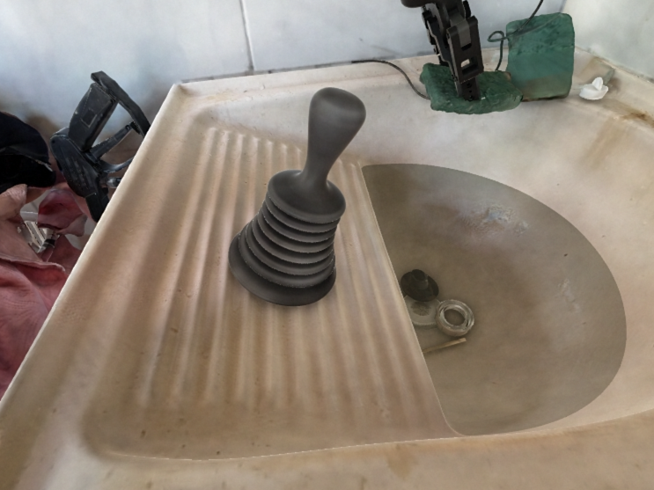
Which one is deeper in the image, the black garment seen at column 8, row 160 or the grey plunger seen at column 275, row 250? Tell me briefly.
The more distant is the black garment.
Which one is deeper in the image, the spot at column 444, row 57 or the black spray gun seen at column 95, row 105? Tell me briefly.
The more distant is the black spray gun seen at column 95, row 105.
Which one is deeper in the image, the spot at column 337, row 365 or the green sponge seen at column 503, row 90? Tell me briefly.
The more distant is the green sponge seen at column 503, row 90.
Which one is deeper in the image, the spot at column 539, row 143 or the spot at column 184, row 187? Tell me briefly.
The more distant is the spot at column 539, row 143.
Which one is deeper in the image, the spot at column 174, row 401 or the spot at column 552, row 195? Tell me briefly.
The more distant is the spot at column 552, row 195.
